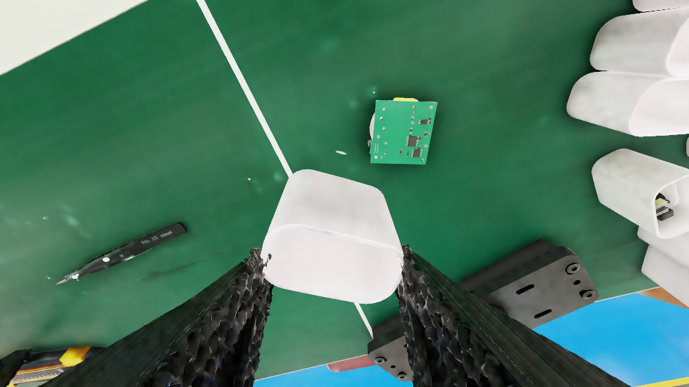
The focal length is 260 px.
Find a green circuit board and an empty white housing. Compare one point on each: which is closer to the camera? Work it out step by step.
Green circuit board: at (402, 129), depth ≈ 15.7 cm
Empty white housing: at (323, 221), depth ≈ 8.3 cm
Comparison: 8.3 < 15.7
Answer: empty white housing
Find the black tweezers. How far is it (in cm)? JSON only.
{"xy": [160, 236], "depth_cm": 20.9}
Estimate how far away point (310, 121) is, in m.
0.172
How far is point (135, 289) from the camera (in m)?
0.242
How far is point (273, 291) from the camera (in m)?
0.247
